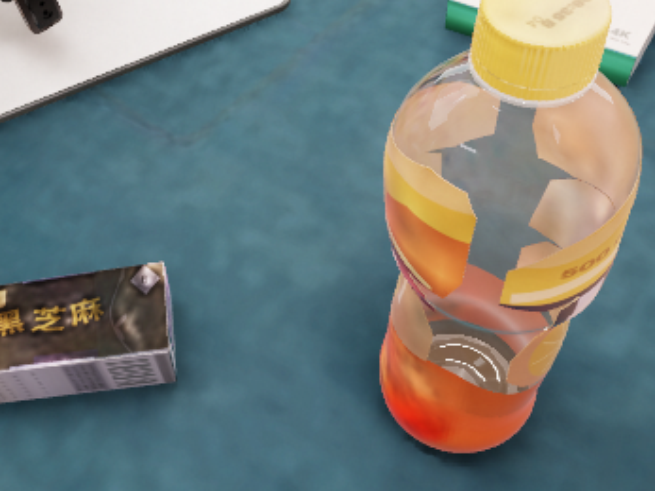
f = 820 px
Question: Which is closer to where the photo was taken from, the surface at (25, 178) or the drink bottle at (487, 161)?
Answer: The drink bottle at (487, 161).

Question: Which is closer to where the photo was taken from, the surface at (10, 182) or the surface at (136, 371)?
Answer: The surface at (136, 371).

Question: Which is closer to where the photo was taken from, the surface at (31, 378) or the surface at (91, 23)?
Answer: The surface at (31, 378).

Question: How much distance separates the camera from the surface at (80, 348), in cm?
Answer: About 34.7 cm.

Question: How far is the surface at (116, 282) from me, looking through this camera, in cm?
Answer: About 36.5 cm.

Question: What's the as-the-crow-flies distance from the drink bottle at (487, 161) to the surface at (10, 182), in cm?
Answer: About 32.4 cm.

